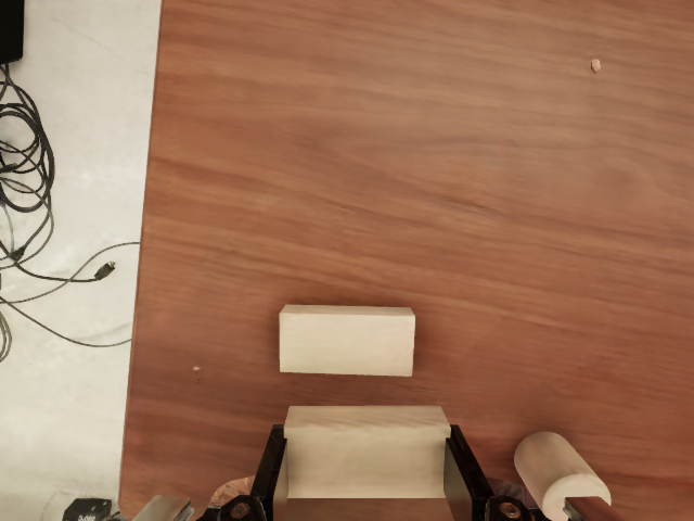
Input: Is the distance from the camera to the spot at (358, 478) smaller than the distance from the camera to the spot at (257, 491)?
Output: nope
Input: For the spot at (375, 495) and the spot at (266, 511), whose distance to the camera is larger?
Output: the spot at (375, 495)
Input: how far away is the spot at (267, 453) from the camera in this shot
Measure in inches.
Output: about 4.8 inches
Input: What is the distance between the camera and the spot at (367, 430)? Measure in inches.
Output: about 5.1 inches
